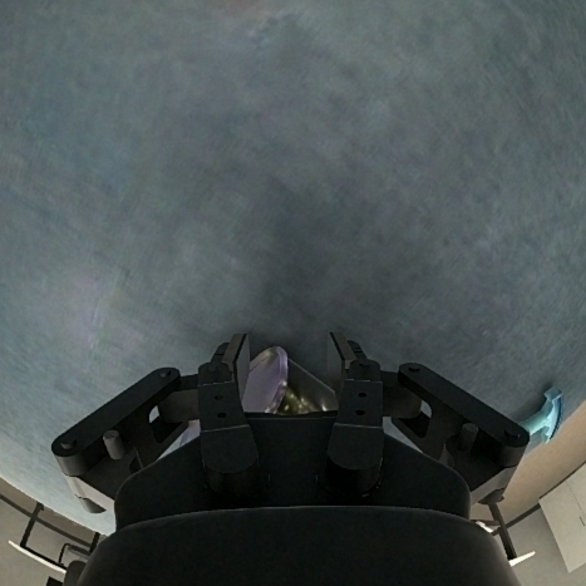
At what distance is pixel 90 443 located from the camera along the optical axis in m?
0.063

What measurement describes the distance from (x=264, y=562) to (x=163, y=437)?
9.3cm

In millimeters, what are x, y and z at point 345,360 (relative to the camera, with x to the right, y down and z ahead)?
(21, 27, 121)

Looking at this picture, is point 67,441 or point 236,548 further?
point 67,441

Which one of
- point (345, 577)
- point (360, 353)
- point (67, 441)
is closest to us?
point (345, 577)

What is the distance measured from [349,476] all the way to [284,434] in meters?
0.027

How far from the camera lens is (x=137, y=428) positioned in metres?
0.082

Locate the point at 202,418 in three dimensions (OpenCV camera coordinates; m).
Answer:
(-0.023, 0.032, 0.073)

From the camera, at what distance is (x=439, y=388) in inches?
3.65

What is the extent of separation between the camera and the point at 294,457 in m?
0.067

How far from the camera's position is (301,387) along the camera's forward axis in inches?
5.81

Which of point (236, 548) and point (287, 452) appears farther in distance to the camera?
point (287, 452)

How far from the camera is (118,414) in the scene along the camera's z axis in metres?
0.078

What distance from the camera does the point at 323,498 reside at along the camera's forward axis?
0.176 ft

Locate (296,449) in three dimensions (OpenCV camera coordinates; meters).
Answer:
(0.001, 0.039, 0.070)

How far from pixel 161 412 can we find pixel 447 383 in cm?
10.6

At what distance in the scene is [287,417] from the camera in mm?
85

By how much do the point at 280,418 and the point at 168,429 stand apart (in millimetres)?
49

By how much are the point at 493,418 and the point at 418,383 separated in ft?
0.100

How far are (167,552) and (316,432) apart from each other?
0.196 feet

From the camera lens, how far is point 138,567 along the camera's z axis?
0.063 ft

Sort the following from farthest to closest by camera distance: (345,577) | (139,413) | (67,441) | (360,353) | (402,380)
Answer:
(360,353) → (402,380) → (139,413) → (67,441) → (345,577)

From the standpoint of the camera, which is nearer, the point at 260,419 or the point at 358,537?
the point at 358,537
